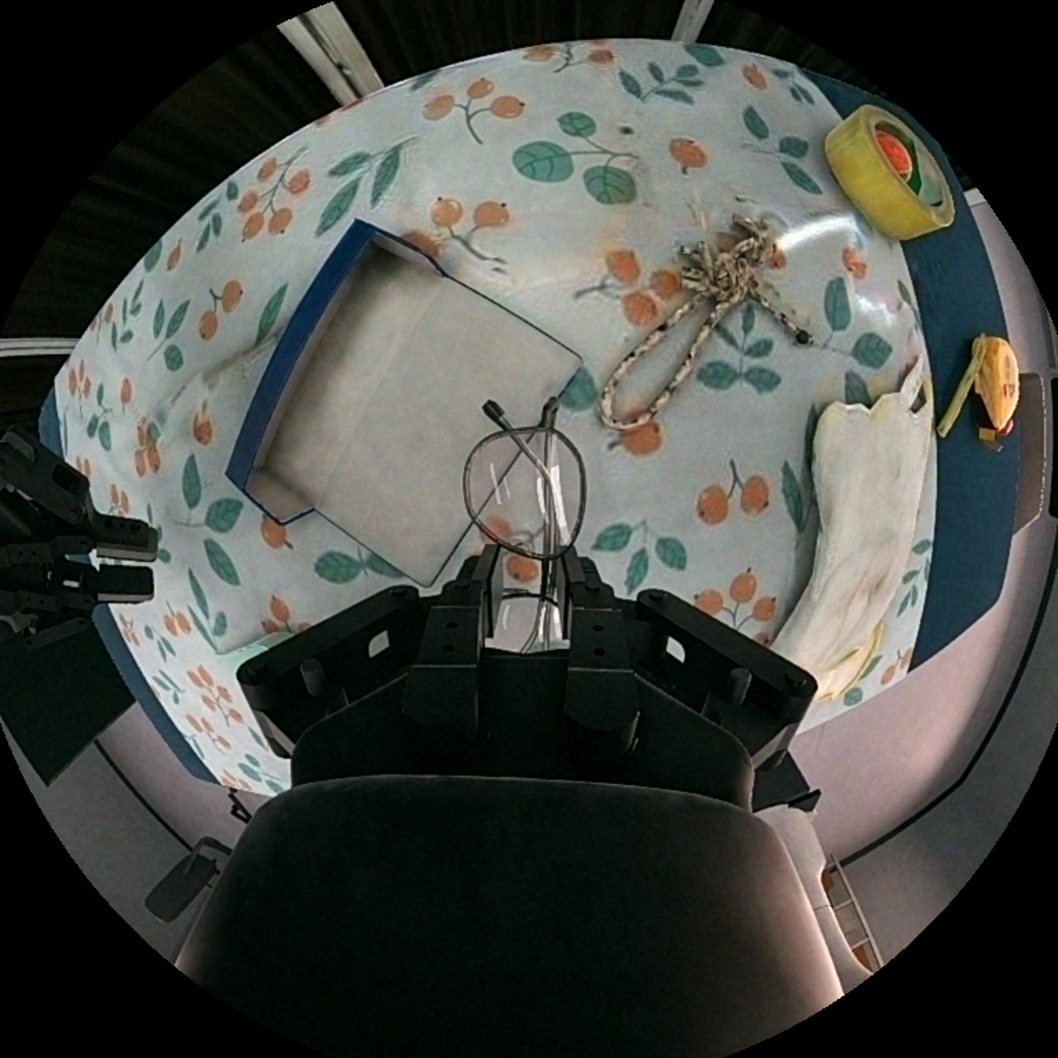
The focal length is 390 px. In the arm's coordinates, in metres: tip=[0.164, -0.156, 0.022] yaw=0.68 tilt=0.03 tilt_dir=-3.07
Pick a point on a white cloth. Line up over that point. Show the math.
White cloth: pixel (876, 451)
Spot straight below the gripper: (534, 527)
Offset right in the picture ≈ 0.218 m
Offset up in the picture ≈ 0.059 m
Picture right, in the arm's axes = (cos(yaw), sin(yaw)) = (cos(0.68), sin(0.68)) = (0.778, 0.629)
Picture up, in the arm's axes = (-sin(yaw), cos(yaw)) = (-0.629, 0.778)
Move = offset right × picture right + offset up × picture up = 0.218 × (0.778, 0.629) + 0.059 × (-0.629, 0.778) = (0.132, 0.183) m
Target = tip + move = (0.164, -0.156) + (0.132, 0.183) = (0.296, 0.027) m
Length of the move = √(0.132² + 0.183²) = 0.226 m
Lined up before moving (within 0.02 m)? 0.226 ≥ 0.02, so no
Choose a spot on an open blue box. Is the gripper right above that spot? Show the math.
Open blue box: pixel (401, 379)
Spot straight below the gripper: (534, 527)
Offset right in the picture ≈ -0.073 m
Offset up in the picture ≈ 0.083 m
Picture right, in the arm's axes = (cos(yaw), sin(yaw)) = (cos(0.68), sin(0.68)) = (0.778, 0.629)
Picture up, in the arm's axes = (-sin(yaw), cos(yaw)) = (-0.629, 0.778)
Move = offset right × picture right + offset up × picture up = -0.073 × (0.778, 0.629) + 0.083 × (-0.629, 0.778) = (-0.109, 0.019) m
Target = tip + move = (0.164, -0.156) + (-0.109, 0.019) = (0.055, -0.137) m
Length of the move = √((-0.109)² + 0.019²) = 0.111 m
Lined up (within 0.02 m)? 0.111 ≥ 0.02, so no
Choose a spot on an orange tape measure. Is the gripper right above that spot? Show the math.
Orange tape measure: pixel (945, 426)
Spot straight below the gripper: (534, 527)
Offset right in the picture ≈ 0.310 m
Offset up in the picture ≈ 0.090 m
Picture right, in the arm's axes = (cos(yaw), sin(yaw)) = (cos(0.68), sin(0.68)) = (0.778, 0.629)
Picture up, in the arm's axes = (-sin(yaw), cos(yaw)) = (-0.629, 0.778)
Move = offset right × picture right + offset up × picture up = 0.310 × (0.778, 0.629) + 0.090 × (-0.629, 0.778) = (0.185, 0.265) m
Target = tip + move = (0.164, -0.156) + (0.185, 0.265) = (0.349, 0.109) m
Length of the move = √(0.185² + 0.265²) = 0.323 m
Lined up (within 0.02 m)? 0.323 ≥ 0.02, so no
